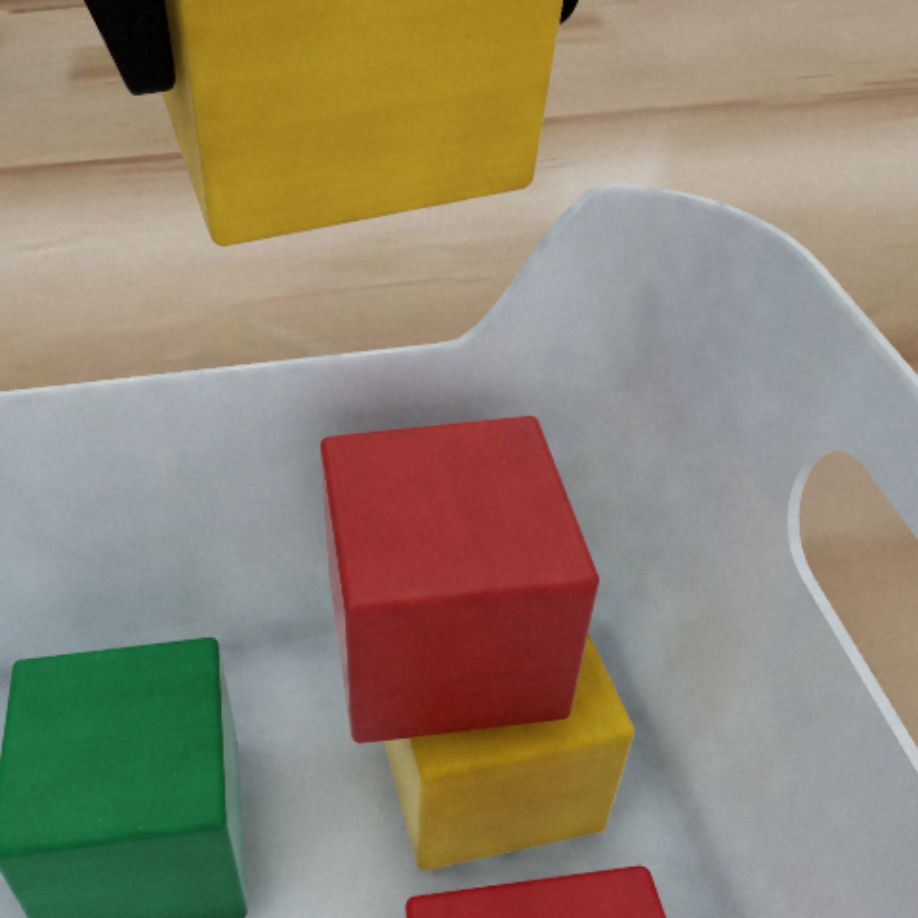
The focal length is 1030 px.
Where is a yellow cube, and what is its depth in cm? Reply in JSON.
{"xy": [529, 791], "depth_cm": 14.3}
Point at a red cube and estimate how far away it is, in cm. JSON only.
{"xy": [413, 552], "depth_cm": 12.3}
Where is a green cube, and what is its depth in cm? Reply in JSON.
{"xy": [136, 787], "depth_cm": 13.4}
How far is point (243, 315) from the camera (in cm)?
26.4
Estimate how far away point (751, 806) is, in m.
0.14
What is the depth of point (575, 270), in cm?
14.9
